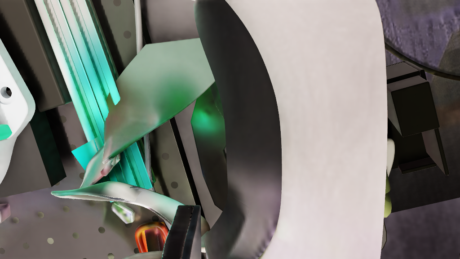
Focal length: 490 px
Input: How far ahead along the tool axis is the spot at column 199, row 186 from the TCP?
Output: 23.6 centimeters from the fingertips.
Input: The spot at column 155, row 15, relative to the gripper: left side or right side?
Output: left
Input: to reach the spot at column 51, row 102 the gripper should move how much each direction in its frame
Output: Roughly 16.8 centimeters to the left, 0.0 centimeters up and 21.4 centimeters forward.
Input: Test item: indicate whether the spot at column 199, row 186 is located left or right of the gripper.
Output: Left for the spot at column 199, row 186.
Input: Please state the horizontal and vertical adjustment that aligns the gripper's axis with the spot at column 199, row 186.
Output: To center the spot at column 199, row 186 on the tool axis, the gripper moves 5.7 centimeters to the left and 7.7 centimeters down.
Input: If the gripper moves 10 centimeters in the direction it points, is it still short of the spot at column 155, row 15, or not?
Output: yes
